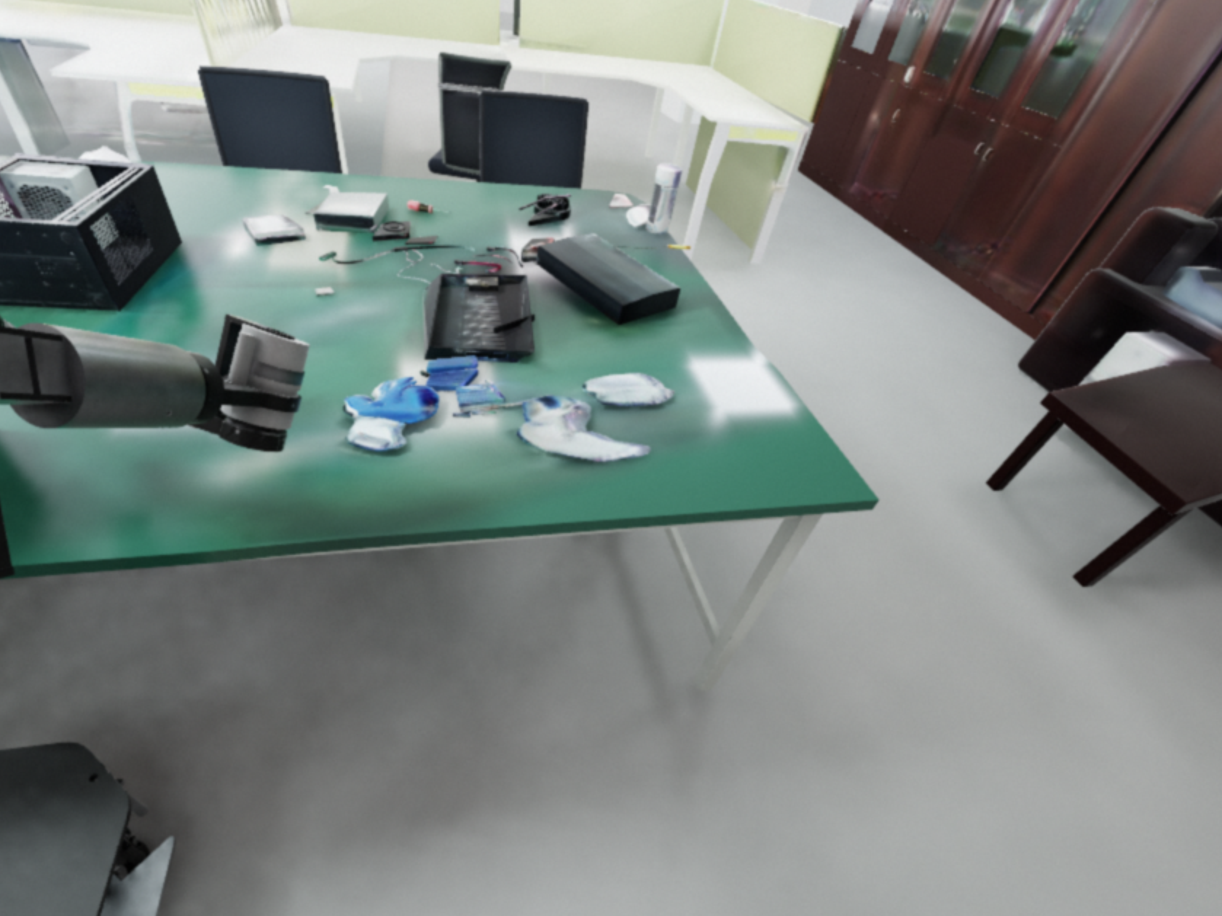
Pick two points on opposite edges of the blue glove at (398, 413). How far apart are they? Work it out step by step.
Real span ≈ 14.8 cm
Endpoints: (354, 423), (438, 404)
Span in the image = sqrt((438 - 354)^2 + (423 - 404)^2) = 86 px
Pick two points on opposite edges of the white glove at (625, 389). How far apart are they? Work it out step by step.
Real span ≈ 17.9 cm
Endpoints: (582, 389), (669, 389)
Span in the image = 669 - 582 = 87 px
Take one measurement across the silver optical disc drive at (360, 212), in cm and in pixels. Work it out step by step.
Real span ≈ 20.2 cm
Endpoints: (316, 212), (387, 212)
Span in the image = 387 - 316 = 71 px
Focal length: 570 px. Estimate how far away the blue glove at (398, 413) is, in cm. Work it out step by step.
Distance = focal length * real span / span in the image = 570 * 14.8 / 86 = 98.1 cm
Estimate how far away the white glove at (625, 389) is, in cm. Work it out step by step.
Distance = focal length * real span / span in the image = 570 * 17.9 / 87 = 117.3 cm
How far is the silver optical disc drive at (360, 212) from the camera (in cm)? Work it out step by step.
Distance = focal length * real span / span in the image = 570 * 20.2 / 71 = 162.2 cm
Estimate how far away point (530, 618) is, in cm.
163.7
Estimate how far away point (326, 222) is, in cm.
150.8
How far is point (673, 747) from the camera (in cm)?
142.0
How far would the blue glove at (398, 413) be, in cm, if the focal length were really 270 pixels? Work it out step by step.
Distance = focal length * real span / span in the image = 270 * 14.8 / 86 = 46.5 cm
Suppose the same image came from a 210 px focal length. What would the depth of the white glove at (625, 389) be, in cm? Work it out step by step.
Distance = focal length * real span / span in the image = 210 * 17.9 / 87 = 43.2 cm
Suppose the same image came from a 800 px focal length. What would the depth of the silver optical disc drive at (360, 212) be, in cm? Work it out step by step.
Distance = focal length * real span / span in the image = 800 * 20.2 / 71 = 227.6 cm
